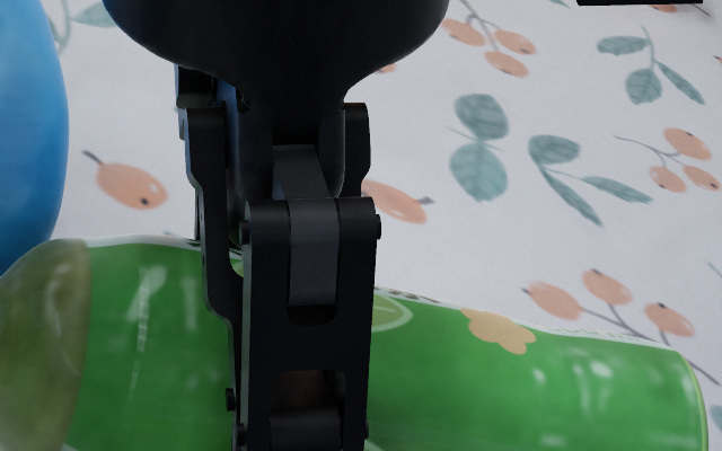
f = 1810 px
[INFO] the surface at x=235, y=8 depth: 34.7 cm
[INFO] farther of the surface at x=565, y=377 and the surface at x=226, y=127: The surface at x=565, y=377
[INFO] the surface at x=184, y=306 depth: 42.4 cm
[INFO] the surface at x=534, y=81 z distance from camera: 74.5 cm
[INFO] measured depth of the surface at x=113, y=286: 42.2 cm
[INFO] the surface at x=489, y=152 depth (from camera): 67.9 cm
